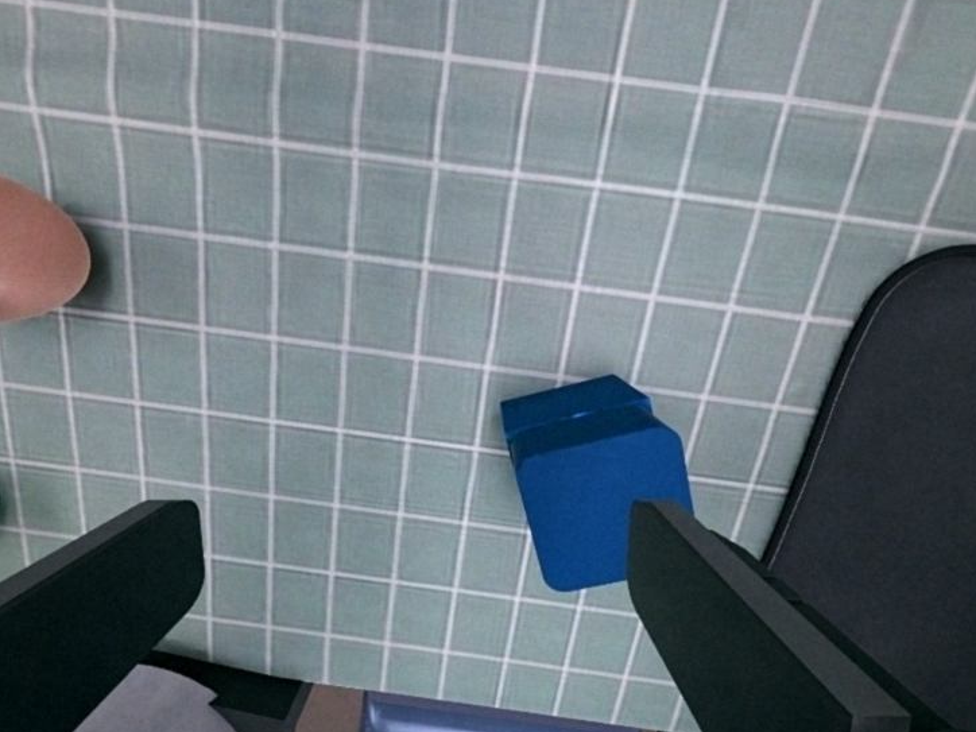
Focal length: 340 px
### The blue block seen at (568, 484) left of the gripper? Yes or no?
no

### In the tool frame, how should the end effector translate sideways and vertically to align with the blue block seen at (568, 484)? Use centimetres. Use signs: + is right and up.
4.6, -1.7

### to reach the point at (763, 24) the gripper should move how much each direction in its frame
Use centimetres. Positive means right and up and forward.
13.8, 17.0, 9.3

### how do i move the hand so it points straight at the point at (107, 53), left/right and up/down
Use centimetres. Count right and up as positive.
-15.7, 16.5

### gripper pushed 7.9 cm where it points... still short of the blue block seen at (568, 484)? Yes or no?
no

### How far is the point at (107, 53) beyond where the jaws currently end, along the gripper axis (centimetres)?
10.2

